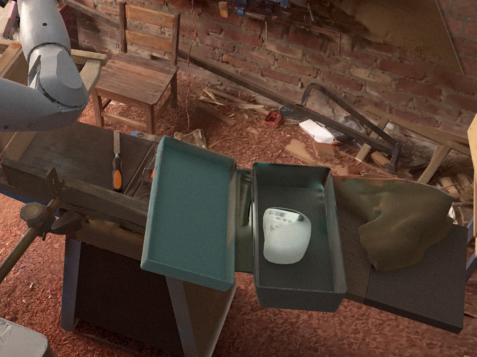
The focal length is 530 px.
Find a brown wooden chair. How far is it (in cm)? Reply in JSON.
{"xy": [125, 80], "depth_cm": 274.0}
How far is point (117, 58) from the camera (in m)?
2.866
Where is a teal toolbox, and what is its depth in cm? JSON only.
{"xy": [206, 237], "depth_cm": 134.6}
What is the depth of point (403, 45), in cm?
247.5
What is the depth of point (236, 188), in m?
1.428
